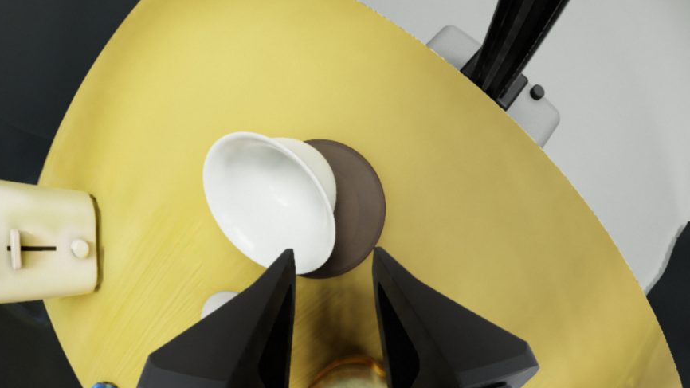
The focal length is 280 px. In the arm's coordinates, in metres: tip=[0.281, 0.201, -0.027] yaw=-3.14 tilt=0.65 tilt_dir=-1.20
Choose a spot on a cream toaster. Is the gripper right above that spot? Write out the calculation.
Cream toaster: at (47, 258)
Where the gripper would land: (361, 242)
Offset right in the image ≈ -0.314 m
Offset up in the image ≈ -0.036 m
Image right, in the arm's axes = (cos(yaw), sin(yaw)) = (cos(-3.14), sin(-3.14)) = (-1.000, -0.002)
Image up, in the arm's axes = (-sin(yaw), cos(yaw)) = (0.002, -1.000)
Move = offset right × image right + offset up × image up = -0.314 × (-1.000, -0.002) + (-0.036) × (0.002, -1.000) = (0.314, 0.037) m
New position = tip + move = (0.281, 0.201) + (0.314, 0.037) = (0.595, 0.238) m
Distance to move = √(0.314² + 0.037²) = 0.316 m
Lined up (within 0.02 m)? 0.316 ≥ 0.02, so no
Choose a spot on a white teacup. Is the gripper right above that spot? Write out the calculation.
White teacup: at (243, 181)
Where the gripper would land: (361, 242)
Offset right in the image ≈ -0.070 m
Offset up in the image ≈ 0.041 m
Image right, in the arm's axes = (cos(yaw), sin(yaw)) = (cos(-3.14), sin(-3.14)) = (-1.000, -0.002)
Image up, in the arm's axes = (-sin(yaw), cos(yaw)) = (0.002, -1.000)
Move = offset right × image right + offset up × image up = -0.070 × (-1.000, -0.002) + 0.041 × (0.002, -1.000) = (0.070, -0.041) m
New position = tip + move = (0.281, 0.201) + (0.070, -0.041) = (0.351, 0.160) m
Distance to move = √(0.070² + (-0.041)²) = 0.081 m
Lined up (within 0.02 m)? 0.081 ≥ 0.02, so no
